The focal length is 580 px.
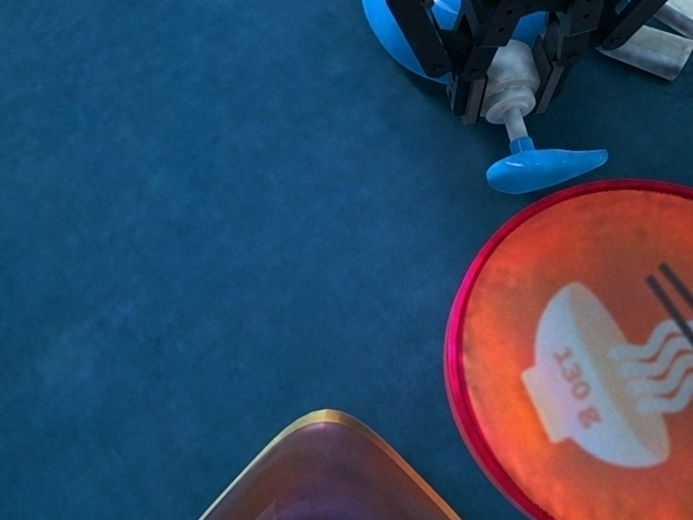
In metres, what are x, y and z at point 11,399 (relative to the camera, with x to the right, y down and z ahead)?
(-0.170, 0.071, 0.296)

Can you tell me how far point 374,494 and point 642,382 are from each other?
0.326ft

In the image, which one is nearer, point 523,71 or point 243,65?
point 523,71

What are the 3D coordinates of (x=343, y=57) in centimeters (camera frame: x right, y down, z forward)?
(-0.2, -12.5, 35.6)

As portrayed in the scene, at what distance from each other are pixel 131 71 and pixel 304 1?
0.118 metres

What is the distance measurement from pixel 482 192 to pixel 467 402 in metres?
0.177

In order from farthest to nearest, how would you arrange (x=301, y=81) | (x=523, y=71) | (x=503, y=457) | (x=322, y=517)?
(x=301, y=81) → (x=523, y=71) → (x=503, y=457) → (x=322, y=517)

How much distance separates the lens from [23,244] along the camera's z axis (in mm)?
323

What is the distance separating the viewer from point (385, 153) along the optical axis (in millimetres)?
334

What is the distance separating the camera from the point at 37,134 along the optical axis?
0.346 m

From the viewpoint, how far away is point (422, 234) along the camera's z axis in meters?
0.317

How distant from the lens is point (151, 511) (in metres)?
0.277

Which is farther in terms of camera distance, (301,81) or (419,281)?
(301,81)

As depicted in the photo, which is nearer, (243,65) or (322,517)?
(322,517)

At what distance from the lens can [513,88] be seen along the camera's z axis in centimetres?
28.7

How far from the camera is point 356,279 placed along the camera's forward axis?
31.0cm

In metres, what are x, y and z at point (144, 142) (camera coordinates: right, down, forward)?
(-0.120, -0.070, 0.342)

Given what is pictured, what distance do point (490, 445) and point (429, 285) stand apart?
146mm

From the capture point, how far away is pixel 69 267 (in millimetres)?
318

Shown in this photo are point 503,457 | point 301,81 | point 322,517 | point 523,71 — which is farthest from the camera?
point 301,81

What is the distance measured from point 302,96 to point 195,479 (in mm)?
219

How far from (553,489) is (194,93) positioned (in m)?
0.291

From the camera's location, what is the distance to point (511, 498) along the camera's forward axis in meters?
0.164
